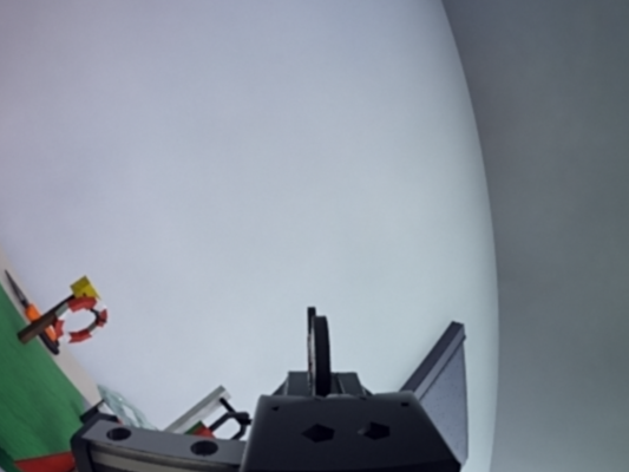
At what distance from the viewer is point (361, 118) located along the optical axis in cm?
107.8

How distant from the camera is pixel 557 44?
114.9 centimetres

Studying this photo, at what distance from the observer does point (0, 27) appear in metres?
0.40

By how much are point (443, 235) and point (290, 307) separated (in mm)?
865

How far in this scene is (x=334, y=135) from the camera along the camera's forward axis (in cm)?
100.5

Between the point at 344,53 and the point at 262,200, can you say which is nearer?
the point at 262,200

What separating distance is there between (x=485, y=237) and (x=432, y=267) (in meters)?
0.64

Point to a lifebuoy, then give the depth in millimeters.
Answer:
[83, 301], 282 millimeters

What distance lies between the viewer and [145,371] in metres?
0.69

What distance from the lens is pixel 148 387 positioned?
69.1 centimetres

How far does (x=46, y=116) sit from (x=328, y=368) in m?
0.70

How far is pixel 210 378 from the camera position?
0.80 metres

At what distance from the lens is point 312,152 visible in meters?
0.95

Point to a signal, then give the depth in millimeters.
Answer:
(194,431), 197 millimeters

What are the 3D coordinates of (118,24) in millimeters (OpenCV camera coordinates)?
(-410, -459, 569)

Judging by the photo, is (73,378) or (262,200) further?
(262,200)

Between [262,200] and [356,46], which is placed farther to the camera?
[356,46]

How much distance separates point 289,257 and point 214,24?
0.64 metres

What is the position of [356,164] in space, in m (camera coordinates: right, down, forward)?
(0.134, -0.224, 1.079)
